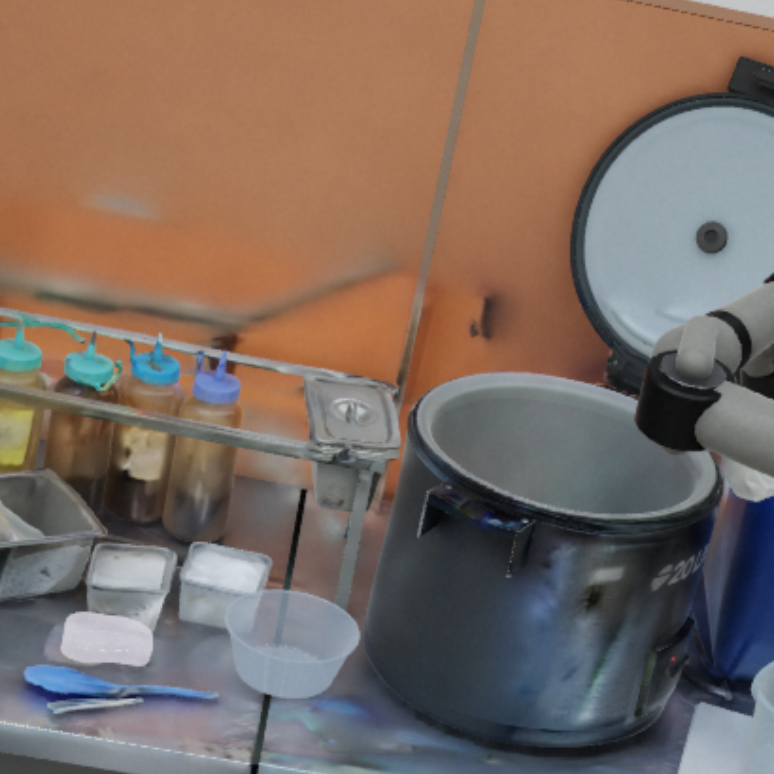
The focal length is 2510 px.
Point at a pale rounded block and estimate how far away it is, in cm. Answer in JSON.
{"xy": [100, 631], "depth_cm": 292.0}
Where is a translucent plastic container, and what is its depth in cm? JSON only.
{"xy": [306, 631], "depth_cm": 302.2}
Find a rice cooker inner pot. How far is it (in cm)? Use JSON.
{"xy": [523, 457], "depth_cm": 313.1}
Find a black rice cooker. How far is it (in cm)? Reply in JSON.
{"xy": [467, 623], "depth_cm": 286.3}
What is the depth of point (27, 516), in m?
3.094
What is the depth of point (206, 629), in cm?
302.8
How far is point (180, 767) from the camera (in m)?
2.796
